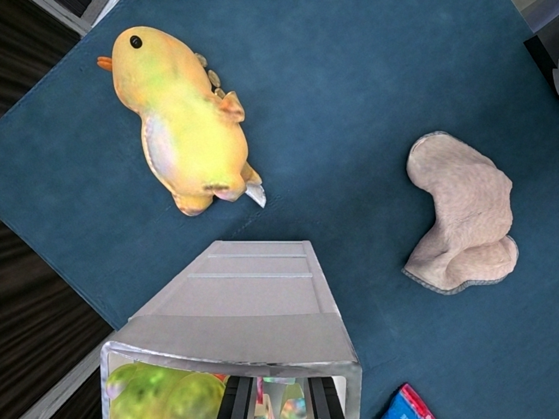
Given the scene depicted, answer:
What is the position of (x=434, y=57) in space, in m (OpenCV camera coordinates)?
(0.203, -0.198, 0.339)

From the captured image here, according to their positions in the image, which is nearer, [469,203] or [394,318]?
[469,203]

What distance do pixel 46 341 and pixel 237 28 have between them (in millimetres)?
875

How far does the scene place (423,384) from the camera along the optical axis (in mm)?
394

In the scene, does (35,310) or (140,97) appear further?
(35,310)

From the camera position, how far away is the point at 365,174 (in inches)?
14.04

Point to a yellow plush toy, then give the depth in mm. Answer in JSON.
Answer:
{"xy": [192, 165], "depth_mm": 275}

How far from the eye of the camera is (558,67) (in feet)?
1.062

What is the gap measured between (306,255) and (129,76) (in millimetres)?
263

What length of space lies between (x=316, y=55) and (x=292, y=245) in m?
0.250

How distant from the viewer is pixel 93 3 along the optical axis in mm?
934

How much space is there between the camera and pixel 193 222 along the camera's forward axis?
363 mm

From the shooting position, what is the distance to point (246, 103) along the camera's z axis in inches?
13.57

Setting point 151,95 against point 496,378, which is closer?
point 151,95

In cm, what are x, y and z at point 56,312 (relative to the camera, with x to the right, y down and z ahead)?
(-61.5, 28.5, 71.8)

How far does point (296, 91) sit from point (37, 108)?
343mm

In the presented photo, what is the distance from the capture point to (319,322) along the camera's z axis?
15.8 cm

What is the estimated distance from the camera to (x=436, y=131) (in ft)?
1.125
